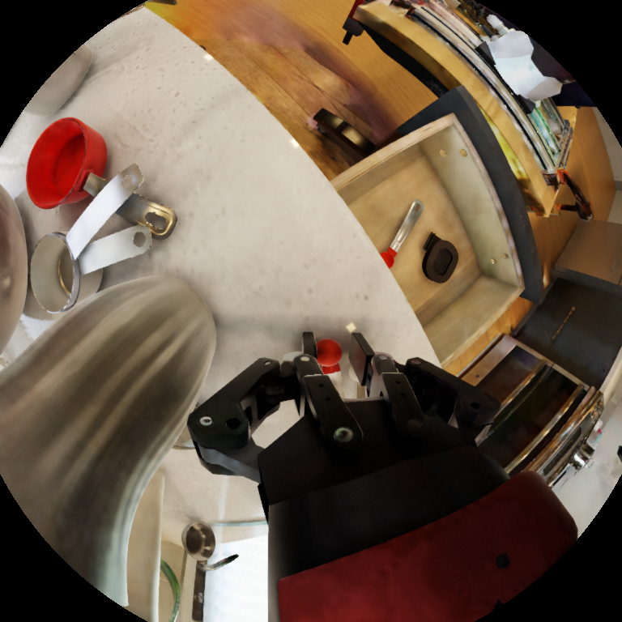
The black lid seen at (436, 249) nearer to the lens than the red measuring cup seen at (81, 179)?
No
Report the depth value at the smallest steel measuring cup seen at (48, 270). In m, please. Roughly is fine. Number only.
0.10
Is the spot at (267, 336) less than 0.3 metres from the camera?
Yes
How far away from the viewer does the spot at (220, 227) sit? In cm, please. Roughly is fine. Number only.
14
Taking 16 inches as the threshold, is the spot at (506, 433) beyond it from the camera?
Yes
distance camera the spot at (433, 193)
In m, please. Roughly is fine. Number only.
0.29
